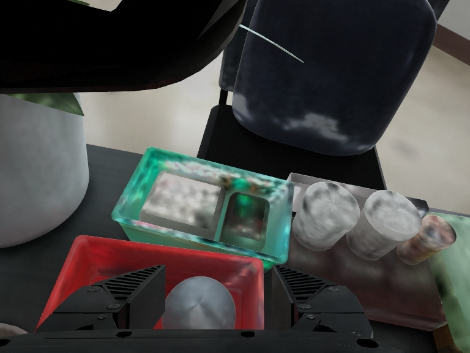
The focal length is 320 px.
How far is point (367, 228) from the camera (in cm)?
28.5
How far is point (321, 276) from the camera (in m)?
0.291
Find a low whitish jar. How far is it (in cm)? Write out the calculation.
Position in the image: (301, 233)
Opposite edges: (293, 218), (333, 245)
Size in pixels = sqrt((333 - 293)**2 + (245 - 218)**2) = 48 px
Actual size ~ 4.4 cm
Depth = focal length * actual size / size in pixels = 320 * 4.4 / 48 = 29.3 cm
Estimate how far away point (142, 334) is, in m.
0.063
